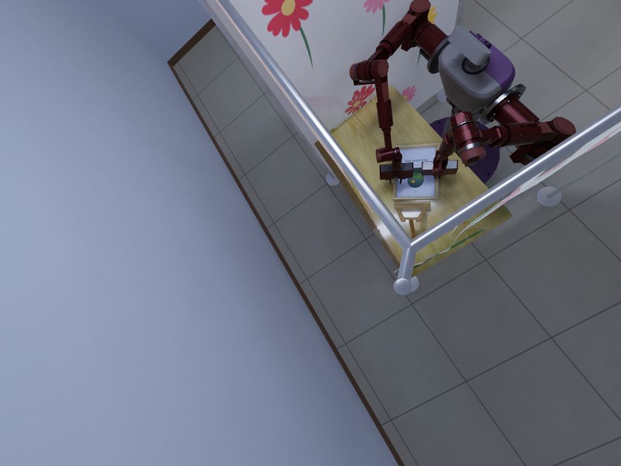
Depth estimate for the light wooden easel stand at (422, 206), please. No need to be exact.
~1.6 m
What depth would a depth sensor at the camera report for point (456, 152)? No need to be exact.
~1.8 m
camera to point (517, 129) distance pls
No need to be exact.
~1.0 m
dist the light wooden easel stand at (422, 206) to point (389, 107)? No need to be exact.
~0.6 m
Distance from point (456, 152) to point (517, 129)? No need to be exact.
~0.8 m
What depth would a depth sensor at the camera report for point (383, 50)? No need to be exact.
~1.2 m
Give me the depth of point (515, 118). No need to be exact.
~1.1 m
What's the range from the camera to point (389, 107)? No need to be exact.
~1.3 m
